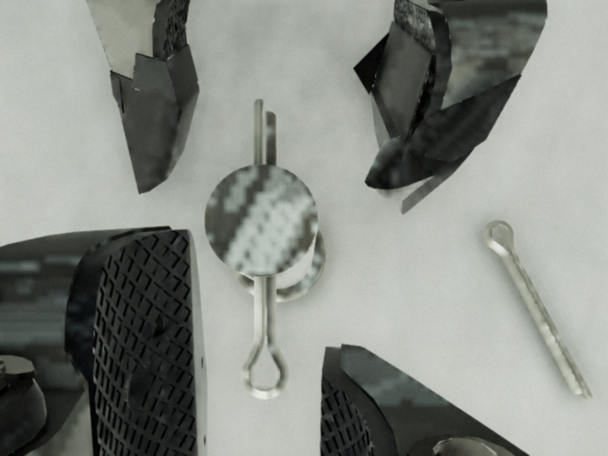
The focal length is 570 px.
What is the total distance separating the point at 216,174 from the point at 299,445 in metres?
0.080

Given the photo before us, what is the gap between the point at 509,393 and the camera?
6.17 inches

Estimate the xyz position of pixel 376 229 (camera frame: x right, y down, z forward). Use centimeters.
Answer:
(2.1, 0.0, 16.3)

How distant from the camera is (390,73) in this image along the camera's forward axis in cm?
12.8

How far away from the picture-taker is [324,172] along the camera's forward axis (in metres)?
0.166

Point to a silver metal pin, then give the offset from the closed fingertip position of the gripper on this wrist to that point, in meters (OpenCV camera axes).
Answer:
(256, 235), offset (-0.002, -0.025, 0.001)

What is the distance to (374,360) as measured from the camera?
80mm

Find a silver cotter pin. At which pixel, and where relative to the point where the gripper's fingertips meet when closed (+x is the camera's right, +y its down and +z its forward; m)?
[264, 320], offset (-0.001, -0.010, 0.003)

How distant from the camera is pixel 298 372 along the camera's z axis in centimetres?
15.8

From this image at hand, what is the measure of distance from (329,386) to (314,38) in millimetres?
125

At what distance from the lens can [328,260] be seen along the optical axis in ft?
0.532

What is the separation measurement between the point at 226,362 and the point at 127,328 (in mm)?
100

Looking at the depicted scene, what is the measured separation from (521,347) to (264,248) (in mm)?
96

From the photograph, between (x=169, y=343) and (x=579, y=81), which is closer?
(x=169, y=343)

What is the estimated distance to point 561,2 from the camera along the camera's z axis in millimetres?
173

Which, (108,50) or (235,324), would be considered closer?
(108,50)

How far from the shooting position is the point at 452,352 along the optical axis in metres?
0.158

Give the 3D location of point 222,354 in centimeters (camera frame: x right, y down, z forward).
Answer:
(-2.3, 3.5, 15.8)

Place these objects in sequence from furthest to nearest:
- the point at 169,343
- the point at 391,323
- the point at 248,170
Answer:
the point at 391,323
the point at 248,170
the point at 169,343
